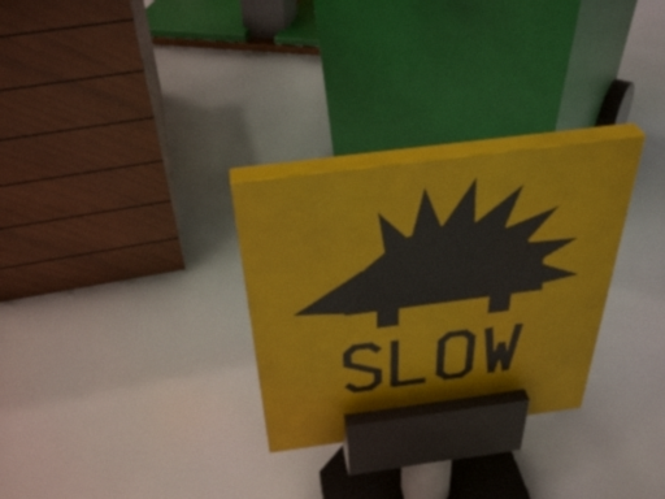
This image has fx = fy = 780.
Does the camera see the point at column 9, row 226 at a greater distance than the sign at pixel column 340, row 316?
=> yes
Estimate the depth separation of the point at column 265, row 7 relative to the point at column 392, row 326. Answer in cm.
=> 27.7 centimetres
Pick the farther one: the point at column 111, row 239 or the point at column 455, row 358.
=> the point at column 111, row 239
